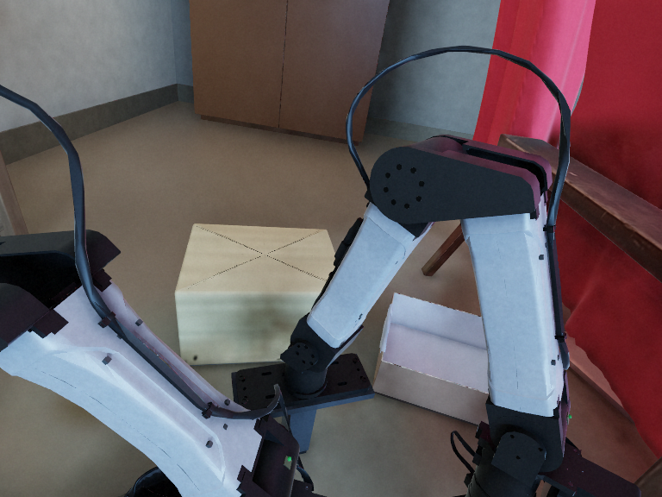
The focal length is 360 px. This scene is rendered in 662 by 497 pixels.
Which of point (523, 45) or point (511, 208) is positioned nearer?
point (511, 208)

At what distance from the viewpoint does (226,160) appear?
5.914ft

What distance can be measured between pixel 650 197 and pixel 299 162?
1.531m

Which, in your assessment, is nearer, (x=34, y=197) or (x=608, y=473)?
(x=608, y=473)

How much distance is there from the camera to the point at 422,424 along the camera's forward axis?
2.345 feet

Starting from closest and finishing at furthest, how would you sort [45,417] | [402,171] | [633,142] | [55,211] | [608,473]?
[402,171], [608,473], [45,417], [633,142], [55,211]

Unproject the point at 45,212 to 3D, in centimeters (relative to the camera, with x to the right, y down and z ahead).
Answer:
(-92.6, -11.6, 115.6)

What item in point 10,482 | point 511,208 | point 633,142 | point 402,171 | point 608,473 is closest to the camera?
point 511,208

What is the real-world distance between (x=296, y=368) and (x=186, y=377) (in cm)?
23.5

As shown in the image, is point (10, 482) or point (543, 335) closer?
point (543, 335)

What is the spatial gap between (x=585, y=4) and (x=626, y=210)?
28.63 inches

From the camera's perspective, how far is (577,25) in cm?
95.6

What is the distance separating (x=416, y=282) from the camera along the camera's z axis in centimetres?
113.5

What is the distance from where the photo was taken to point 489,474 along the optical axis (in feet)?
1.198

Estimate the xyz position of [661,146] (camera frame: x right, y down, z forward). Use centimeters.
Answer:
(58.3, -18.0, 62.9)

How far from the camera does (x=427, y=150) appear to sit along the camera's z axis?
271 millimetres

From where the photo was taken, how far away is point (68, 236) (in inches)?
9.46

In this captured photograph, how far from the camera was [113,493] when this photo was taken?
54.0 centimetres

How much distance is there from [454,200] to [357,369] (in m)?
0.393

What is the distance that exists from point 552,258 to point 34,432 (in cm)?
79.7

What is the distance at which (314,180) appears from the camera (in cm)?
174.3

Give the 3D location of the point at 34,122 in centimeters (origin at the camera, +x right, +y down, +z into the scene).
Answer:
(-124.6, -52.6, 149.7)

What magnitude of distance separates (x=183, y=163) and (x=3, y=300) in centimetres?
164.2
